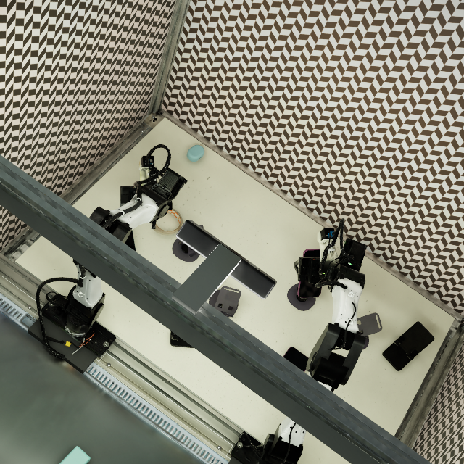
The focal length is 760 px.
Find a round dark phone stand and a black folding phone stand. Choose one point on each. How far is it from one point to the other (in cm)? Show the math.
Round dark phone stand: at (303, 304), depth: about 219.2 cm
Black folding phone stand: at (411, 338), depth: about 213.1 cm
Difference in the image plane: about 31.2 cm
Depth difference = 219.2 - 213.1 = 6.1 cm
Total distance = sqrt(difference in the image plane^2 + depth difference^2) = sqrt(31.2^2 + 6.1^2) = 31.8 cm
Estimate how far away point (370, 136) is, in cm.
207.2
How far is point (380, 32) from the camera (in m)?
1.833
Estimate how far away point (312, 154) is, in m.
2.237
